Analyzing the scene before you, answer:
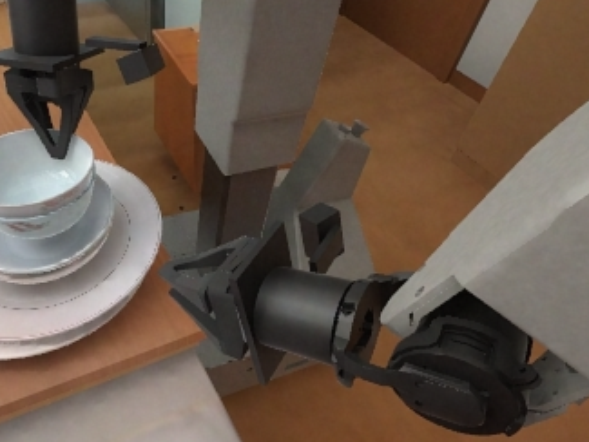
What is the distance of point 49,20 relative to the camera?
14.35 inches

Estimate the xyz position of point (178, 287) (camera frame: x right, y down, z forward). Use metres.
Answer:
(-0.088, 0.049, 0.338)

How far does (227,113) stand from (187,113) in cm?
78.3

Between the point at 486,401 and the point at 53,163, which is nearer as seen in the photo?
the point at 486,401

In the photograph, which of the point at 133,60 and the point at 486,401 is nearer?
the point at 486,401

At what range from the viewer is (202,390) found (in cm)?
45.6

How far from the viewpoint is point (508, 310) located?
9.27 inches

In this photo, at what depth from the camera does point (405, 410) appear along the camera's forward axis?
136.5cm

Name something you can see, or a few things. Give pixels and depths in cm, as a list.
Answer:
- light blue bowl [38,223]: 36.8 cm

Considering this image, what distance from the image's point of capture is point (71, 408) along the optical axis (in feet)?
1.34

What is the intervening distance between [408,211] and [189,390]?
1.64 m

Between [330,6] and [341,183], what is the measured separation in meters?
0.48

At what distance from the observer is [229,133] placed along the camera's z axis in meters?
0.83

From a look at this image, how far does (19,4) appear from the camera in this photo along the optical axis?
0.35 m

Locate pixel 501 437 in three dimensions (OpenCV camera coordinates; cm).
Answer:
(53.1, 58.7, 137.9)

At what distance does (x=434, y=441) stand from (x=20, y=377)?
1200 mm

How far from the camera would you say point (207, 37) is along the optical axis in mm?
823

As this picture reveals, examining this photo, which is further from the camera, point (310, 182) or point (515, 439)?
point (515, 439)
